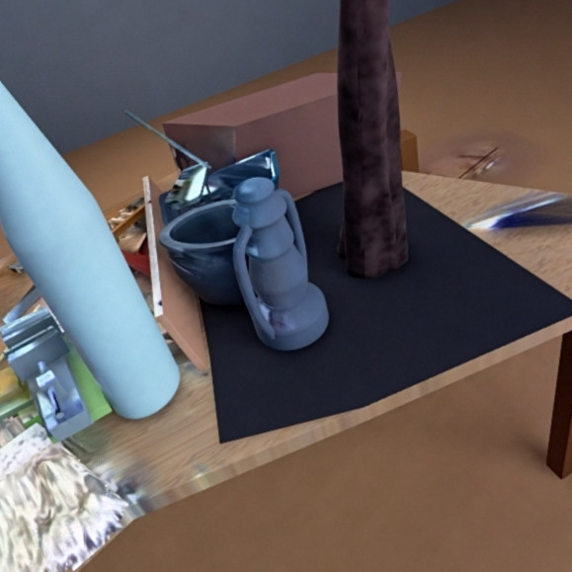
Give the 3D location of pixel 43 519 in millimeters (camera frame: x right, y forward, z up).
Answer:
(-313, 730, -299)

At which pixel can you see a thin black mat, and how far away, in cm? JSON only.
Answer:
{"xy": [424, 301], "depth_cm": 87.1}

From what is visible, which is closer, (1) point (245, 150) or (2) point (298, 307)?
(2) point (298, 307)

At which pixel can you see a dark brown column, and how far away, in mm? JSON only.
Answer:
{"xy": [367, 237], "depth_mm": 868}

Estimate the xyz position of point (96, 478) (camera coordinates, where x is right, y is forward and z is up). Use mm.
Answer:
(-256, 759, -257)

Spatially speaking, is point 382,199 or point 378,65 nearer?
point 378,65

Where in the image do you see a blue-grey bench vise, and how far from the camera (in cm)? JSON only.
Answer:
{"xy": [45, 394], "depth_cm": 75.6}

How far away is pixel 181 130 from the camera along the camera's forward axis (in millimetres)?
1117

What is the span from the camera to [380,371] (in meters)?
0.791

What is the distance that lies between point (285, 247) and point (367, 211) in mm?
158

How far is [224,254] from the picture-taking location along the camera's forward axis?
0.860 meters

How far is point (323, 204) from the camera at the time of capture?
1.129 m

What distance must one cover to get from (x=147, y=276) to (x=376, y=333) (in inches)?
18.43

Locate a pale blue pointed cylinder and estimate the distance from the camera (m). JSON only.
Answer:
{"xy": [56, 236], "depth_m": 0.599}

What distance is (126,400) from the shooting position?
0.785 meters

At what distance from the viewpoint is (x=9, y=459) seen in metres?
0.795

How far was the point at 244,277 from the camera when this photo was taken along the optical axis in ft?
2.408

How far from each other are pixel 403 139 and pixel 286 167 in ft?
1.160

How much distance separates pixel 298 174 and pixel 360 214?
33.8cm

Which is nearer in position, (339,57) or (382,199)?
(339,57)

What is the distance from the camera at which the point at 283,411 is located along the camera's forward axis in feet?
2.551
